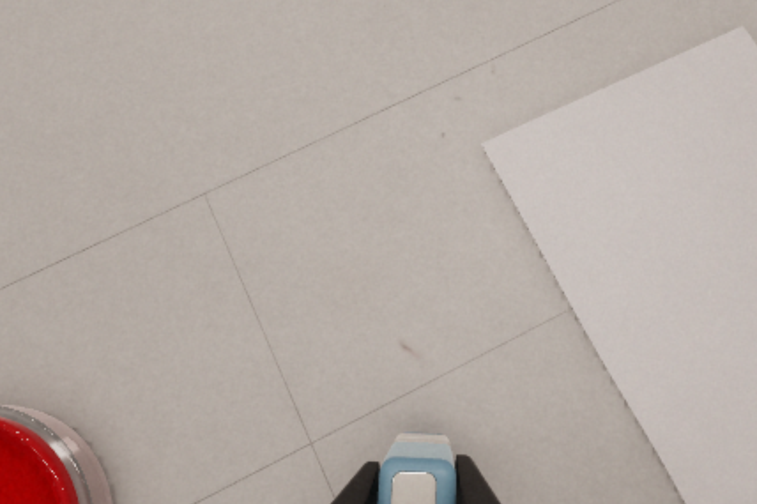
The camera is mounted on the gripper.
How far must I translate sideways so my jaws align with the white paper sheet at (692, 308)? Use a full sentence.
=> The left/right displacement of the white paper sheet at (692, 308) relative to the tool tip is 8.4 cm right.
For the TCP to reach point (579, 175), what translation is needed in the TCP frame? Use a full sentence.
=> Relative to the gripper's fingertips, point (579, 175) is positioned 5.1 cm right, 5.6 cm up and 8.2 cm forward.
Relative to the hand, does point (720, 453) fall on the left or right? Use a full sentence.
=> To grasp point (720, 453), the jaws have to slide right.
After going 11 cm forward, am I still short of the white paper sheet at (692, 308)? Answer yes or no.
=> No.
